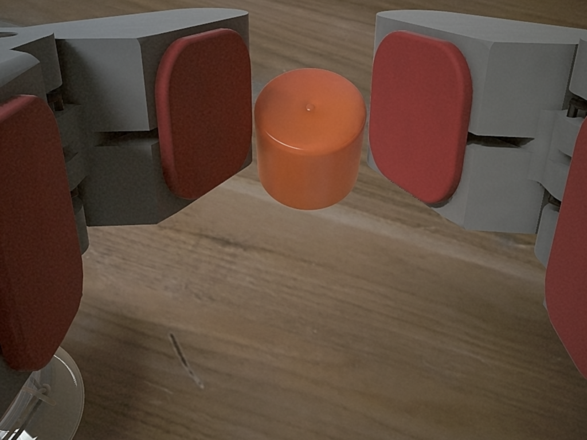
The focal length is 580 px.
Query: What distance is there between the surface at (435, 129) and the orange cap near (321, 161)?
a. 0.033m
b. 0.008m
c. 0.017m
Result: a
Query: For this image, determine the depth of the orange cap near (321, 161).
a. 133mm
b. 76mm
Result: a
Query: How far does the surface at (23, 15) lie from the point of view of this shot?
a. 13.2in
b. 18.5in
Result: b
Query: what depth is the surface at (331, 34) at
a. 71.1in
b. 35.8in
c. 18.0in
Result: c
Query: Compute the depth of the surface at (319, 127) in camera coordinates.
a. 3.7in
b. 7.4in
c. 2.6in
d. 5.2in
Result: d
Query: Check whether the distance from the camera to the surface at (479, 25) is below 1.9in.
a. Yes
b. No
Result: b
